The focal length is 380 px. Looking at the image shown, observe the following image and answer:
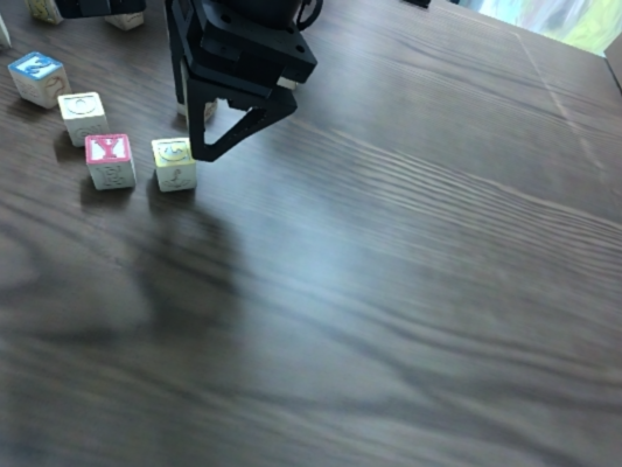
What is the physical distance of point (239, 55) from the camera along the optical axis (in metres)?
0.20

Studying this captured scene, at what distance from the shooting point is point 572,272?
37.0 cm

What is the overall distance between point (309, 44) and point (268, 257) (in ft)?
1.10

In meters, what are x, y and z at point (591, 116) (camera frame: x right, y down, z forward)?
(0.422, -0.177, 0.562)

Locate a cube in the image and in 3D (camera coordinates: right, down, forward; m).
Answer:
(47, 81), at (-0.227, -0.131, 0.328)

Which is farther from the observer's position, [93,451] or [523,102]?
[523,102]

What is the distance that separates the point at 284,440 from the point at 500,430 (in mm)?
155

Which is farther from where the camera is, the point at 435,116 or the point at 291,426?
the point at 435,116

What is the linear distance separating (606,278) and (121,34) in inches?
22.79

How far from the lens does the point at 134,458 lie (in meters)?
0.21

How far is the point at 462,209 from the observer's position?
0.39 metres

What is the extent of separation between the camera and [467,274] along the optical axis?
34.0 cm

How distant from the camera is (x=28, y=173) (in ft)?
0.99

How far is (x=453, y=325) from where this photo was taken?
0.31 meters

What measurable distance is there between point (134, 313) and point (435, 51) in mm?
547

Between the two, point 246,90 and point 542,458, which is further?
point 542,458

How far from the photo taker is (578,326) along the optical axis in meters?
0.34

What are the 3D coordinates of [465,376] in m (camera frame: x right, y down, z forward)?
(0.117, 0.108, 0.285)
